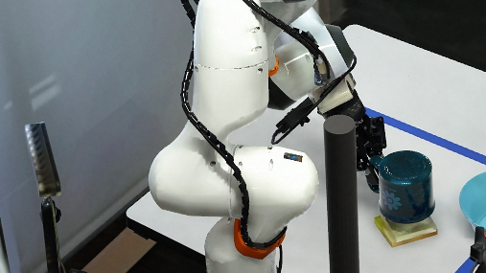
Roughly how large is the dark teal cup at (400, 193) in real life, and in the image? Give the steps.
Actual span ≈ 13.1 cm
Opposite edges: (397, 151), (403, 224)
Span in the image = sqrt((403 - 397)^2 + (224 - 151)^2) = 73 px
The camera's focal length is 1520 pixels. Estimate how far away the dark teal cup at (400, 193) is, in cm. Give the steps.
Distance from the camera = focal length * actual span / span in the image = 1520 * 13.1 / 73 = 272.8 cm
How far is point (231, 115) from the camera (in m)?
2.213
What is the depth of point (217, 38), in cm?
218.5
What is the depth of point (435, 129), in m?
3.041
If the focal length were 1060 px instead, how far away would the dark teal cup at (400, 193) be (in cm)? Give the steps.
Distance from the camera = focal length * actual span / span in the image = 1060 * 13.1 / 73 = 190.2 cm
